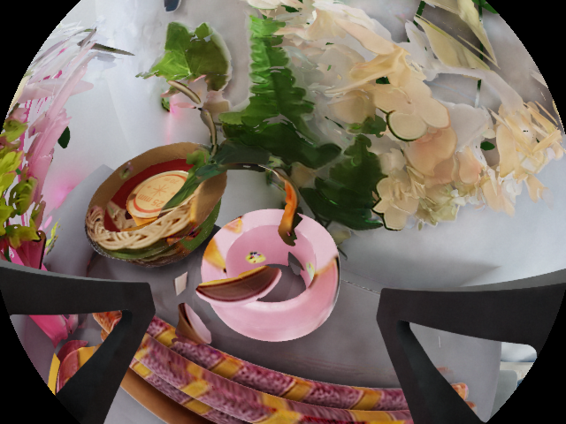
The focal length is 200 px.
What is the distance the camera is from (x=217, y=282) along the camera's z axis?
8.7 centimetres

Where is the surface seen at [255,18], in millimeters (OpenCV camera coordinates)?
(-17, -121, 85)

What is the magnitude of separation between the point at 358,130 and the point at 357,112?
0.041ft

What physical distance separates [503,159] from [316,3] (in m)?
0.14

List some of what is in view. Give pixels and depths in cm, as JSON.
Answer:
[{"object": "pink ribbon roll", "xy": [294, 320], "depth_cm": 7.8}, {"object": "peach blossom spray", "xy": [433, 156], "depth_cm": 9.3}, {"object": "orange ribbon spool", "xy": [143, 200], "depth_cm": 13.3}, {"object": "pink wrapped flower bouquet", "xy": [64, 145], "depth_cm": 7.5}]

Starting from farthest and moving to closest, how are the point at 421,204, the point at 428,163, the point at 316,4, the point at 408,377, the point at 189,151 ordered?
1. the point at 189,151
2. the point at 421,204
3. the point at 428,163
4. the point at 316,4
5. the point at 408,377

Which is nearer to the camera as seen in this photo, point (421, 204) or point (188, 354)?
point (188, 354)

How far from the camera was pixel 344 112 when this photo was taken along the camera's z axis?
0.11 meters

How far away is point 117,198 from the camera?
160mm

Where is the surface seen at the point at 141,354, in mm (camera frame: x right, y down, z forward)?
(-76, 76, 69)

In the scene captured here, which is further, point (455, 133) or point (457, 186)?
point (457, 186)

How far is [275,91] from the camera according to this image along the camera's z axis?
0.12 metres

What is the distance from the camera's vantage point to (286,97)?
117 millimetres

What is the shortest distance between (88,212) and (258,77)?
173mm

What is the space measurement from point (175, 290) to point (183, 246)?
3.5cm

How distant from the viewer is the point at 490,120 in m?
0.07

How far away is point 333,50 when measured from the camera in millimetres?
89

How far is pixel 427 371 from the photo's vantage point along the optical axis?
0.03m
